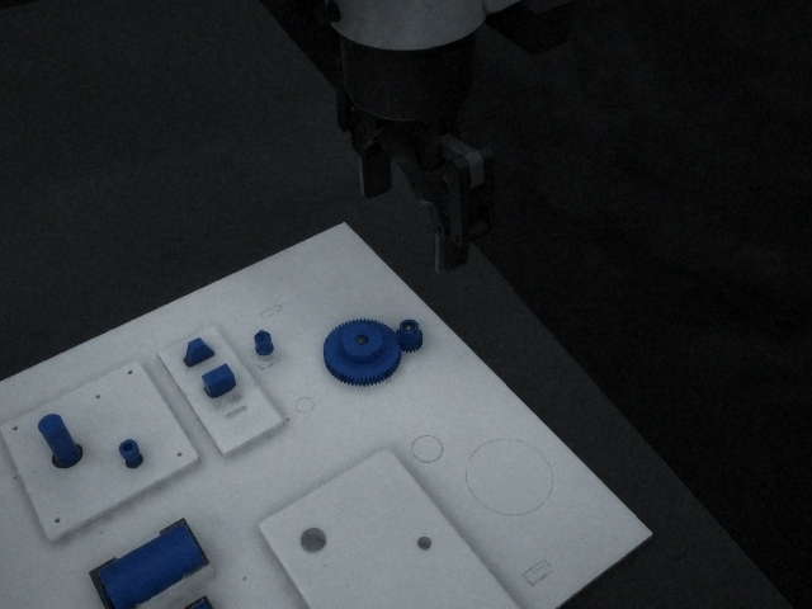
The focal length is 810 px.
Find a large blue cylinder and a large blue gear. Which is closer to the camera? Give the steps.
Large blue cylinder: pixel (156, 575), depth ≈ 50.1 cm
Large blue gear: pixel (352, 355), depth ≈ 62.9 cm
Comparison: 50.1 < 62.9
Answer: large blue cylinder
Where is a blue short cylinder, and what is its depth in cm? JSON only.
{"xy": [61, 437], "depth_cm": 55.6}
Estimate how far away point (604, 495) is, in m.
0.57
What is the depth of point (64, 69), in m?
0.96
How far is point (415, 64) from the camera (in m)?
0.42
